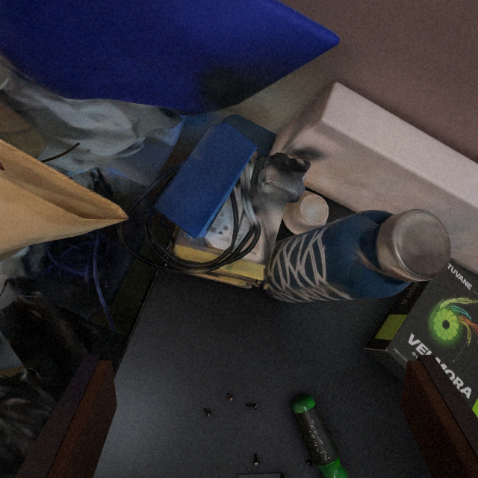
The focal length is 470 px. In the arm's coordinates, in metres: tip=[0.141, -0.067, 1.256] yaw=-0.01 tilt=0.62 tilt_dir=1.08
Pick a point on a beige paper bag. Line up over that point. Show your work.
Beige paper bag: pixel (33, 187)
Going straight down, the gripper lands at: (101, 318)
Offset right in the image ≈ -0.091 m
Offset up in the image ≈ 0.124 m
Image right, in the arm's axes = (cos(yaw), sin(yaw)) = (cos(-0.01), sin(-0.01)) = (1.000, -0.010)
Image up, in the arm's axes = (-sin(yaw), cos(yaw)) = (0.010, 1.000)
Move = offset right × image right + offset up × image up = -0.091 × (1.000, -0.010) + 0.124 × (0.010, 1.000) = (-0.090, 0.125) m
Target = tip + move = (0.141, -0.067) + (-0.090, 0.125) = (0.051, 0.058) m
Distance to move = √((-0.090)² + 0.125²) = 0.154 m
Lined up already (within 0.02 m)? 0.154 ≥ 0.02, so no
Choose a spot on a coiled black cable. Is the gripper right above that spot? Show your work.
Coiled black cable: pixel (184, 264)
Going straight down, the gripper lands at: (101, 318)
Offset right in the image ≈ 0.052 m
Offset up in the image ≈ 0.067 m
Image right, in the arm's axes = (cos(yaw), sin(yaw)) = (cos(-0.01), sin(-0.01)) = (1.000, -0.010)
Image up, in the arm's axes = (-sin(yaw), cos(yaw)) = (0.010, 1.000)
Move = offset right × image right + offset up × image up = 0.052 × (1.000, -0.010) + 0.067 × (0.010, 1.000) = (0.053, 0.066) m
Target = tip + move = (0.141, -0.067) + (0.053, 0.066) = (0.194, -0.001) m
Distance to move = √(0.053² + 0.066²) = 0.085 m
Lined up (within 0.02 m)? 0.085 ≥ 0.02, so no
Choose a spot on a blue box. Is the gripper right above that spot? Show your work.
Blue box: pixel (223, 164)
Going straight down, the gripper lands at: (101, 318)
Offset right in the image ≈ 0.078 m
Offset up in the image ≈ 0.160 m
Image right, in the arm's axes = (cos(yaw), sin(yaw)) = (cos(-0.01), sin(-0.01)) = (1.000, -0.010)
Image up, in the arm's axes = (-sin(yaw), cos(yaw)) = (0.010, 1.000)
Move = offset right × image right + offset up × image up = 0.078 × (1.000, -0.010) + 0.160 × (0.010, 1.000) = (0.080, 0.159) m
Target = tip + move = (0.141, -0.067) + (0.080, 0.159) = (0.221, 0.092) m
Distance to move = √(0.080² + 0.159²) = 0.178 m
Lined up (within 0.02 m)? 0.178 ≥ 0.02, so no
